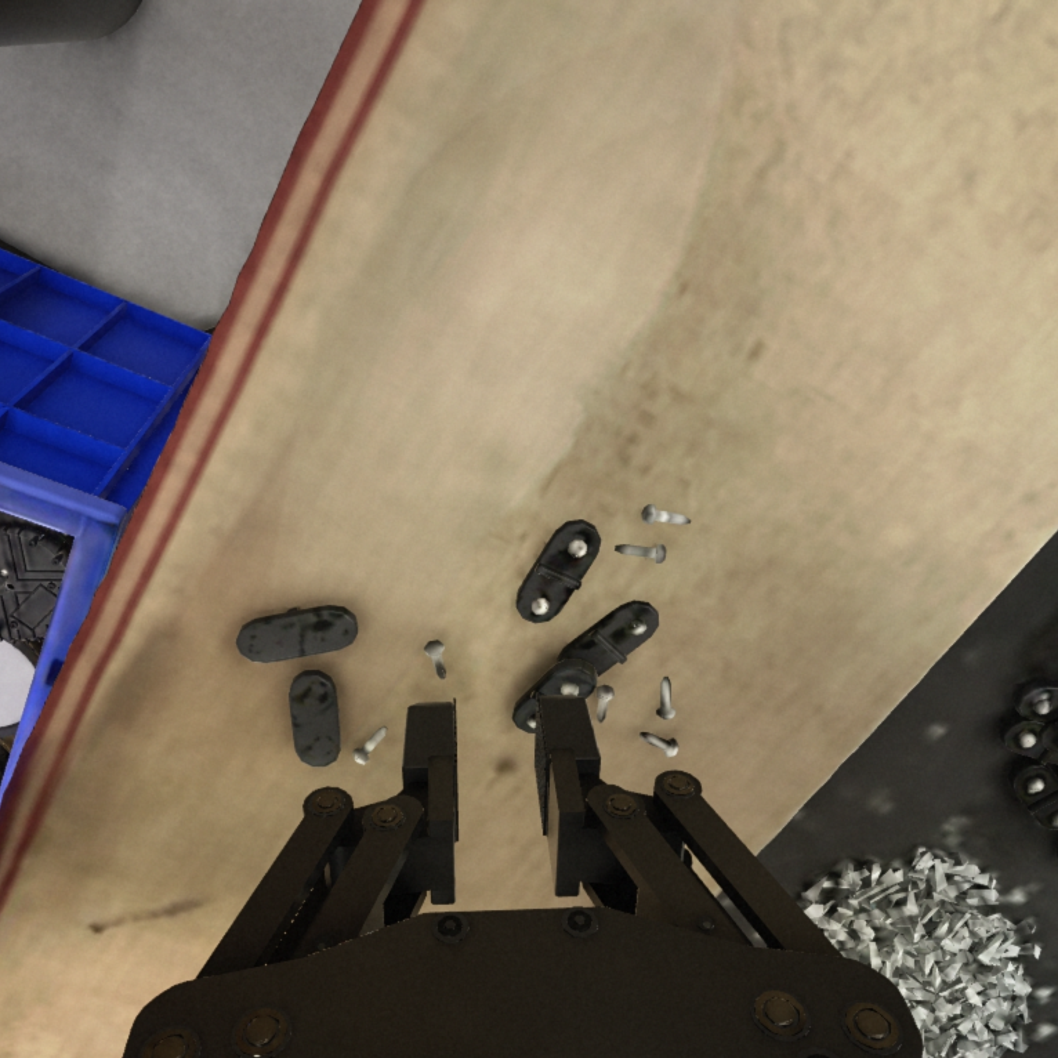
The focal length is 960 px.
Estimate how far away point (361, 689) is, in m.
0.198
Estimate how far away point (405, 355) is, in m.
0.164
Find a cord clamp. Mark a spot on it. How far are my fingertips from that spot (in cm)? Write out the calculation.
Where the fingertips would meet: at (495, 719), depth ≈ 17.6 cm
Cord clamp: at (299, 638), depth ≈ 18.6 cm
Forward = object depth - fingertip depth = 18.6 - 17.6 = 1.0 cm
Right of the fingertips ≈ -3.8 cm
Down from the fingertips ≈ -1.4 cm
Distance = √(forward² + right² + down²) = √(1.0² + (-3.8)² + (-1.4)²) = 4.2 cm
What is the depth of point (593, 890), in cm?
14.9
